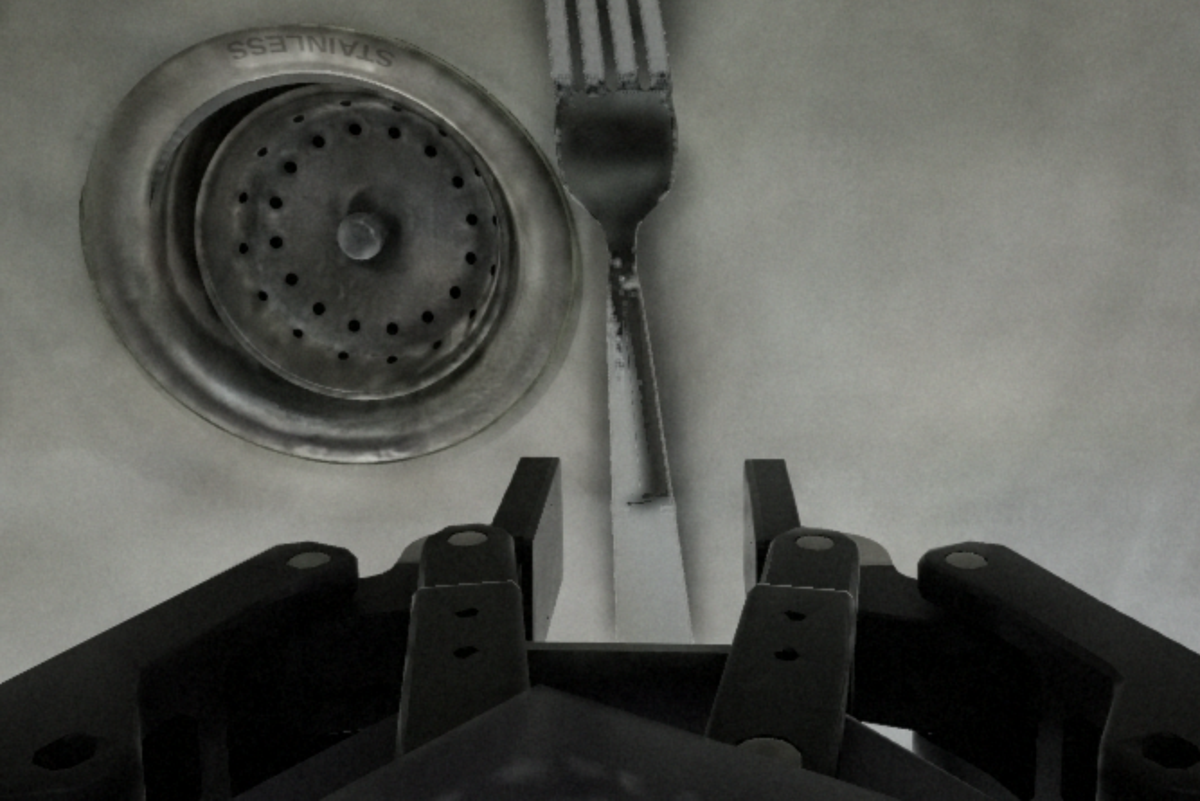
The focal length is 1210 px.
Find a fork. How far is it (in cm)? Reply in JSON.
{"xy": [619, 126], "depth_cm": 26.5}
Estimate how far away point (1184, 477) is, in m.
0.30
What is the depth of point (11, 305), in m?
0.28
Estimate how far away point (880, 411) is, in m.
0.30
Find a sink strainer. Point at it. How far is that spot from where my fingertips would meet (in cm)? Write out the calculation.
Where the fingertips would meet: at (653, 511), depth ≈ 20.4 cm
Sink strainer: at (321, 236), depth ≈ 31.9 cm
Ahead = object depth − fingertip depth = 31.9 − 20.4 = 11.5 cm
Right of the fingertips ≈ -9.1 cm
Down from the fingertips ≈ -5.1 cm
Straight-line distance = √(ahead² + right² + down²) = √(11.5² + (-9.1)² + (-5.1)²) = 15.5 cm
